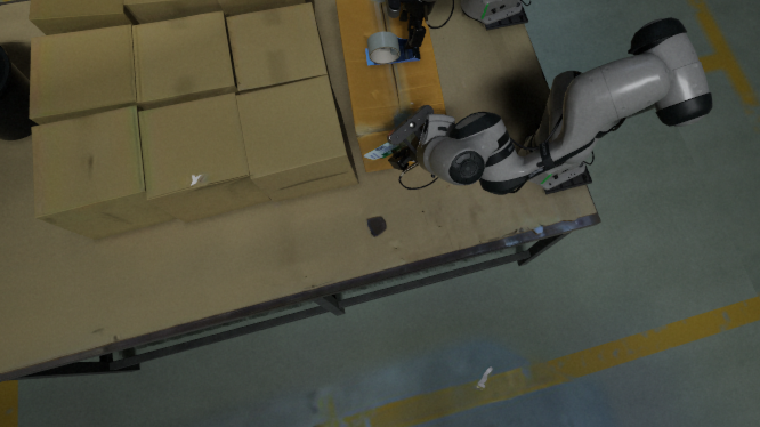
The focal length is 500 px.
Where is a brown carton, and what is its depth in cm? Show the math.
Position in the image: (207, 131)
Endpoints: (183, 103), (213, 215)
Size in pixels = √((213 − 183)² + (215 − 103)²) = 116 px
Physical size ≈ 34.1 cm
Distance from the camera = focal length × physical size ÷ size in pixels = 500 × 34.1 ÷ 116 = 147.0 cm
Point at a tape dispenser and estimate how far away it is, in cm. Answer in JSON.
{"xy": [380, 50], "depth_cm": 142.6}
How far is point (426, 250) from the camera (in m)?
1.53
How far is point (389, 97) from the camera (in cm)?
139.2
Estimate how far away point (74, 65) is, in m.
1.38
